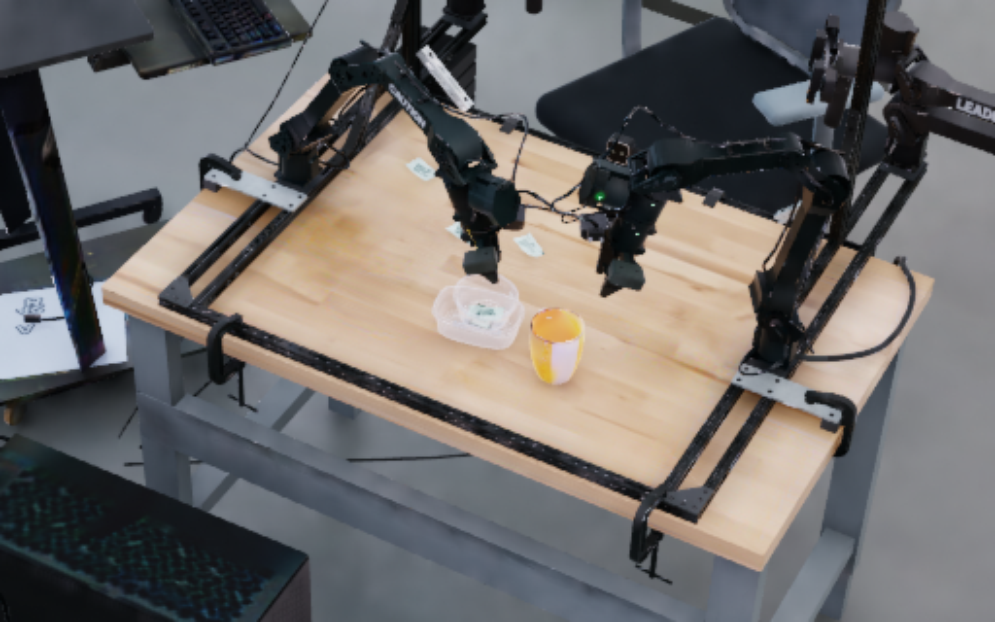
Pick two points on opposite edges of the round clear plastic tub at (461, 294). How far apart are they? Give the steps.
True size ≈ 10.7 cm
Opposite edges: (454, 302), (518, 302)
Size in pixels = 518 - 454 = 64 px
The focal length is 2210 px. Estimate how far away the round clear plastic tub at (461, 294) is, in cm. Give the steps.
Depth = focal length · true size / size in pixels = 2210 · 10.7 / 64 = 369.5 cm
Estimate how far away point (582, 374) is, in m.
3.62
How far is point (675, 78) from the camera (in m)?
4.82
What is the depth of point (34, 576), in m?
3.66
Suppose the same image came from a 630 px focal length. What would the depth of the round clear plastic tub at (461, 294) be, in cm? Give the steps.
Depth = focal length · true size / size in pixels = 630 · 10.7 / 64 = 105.3 cm
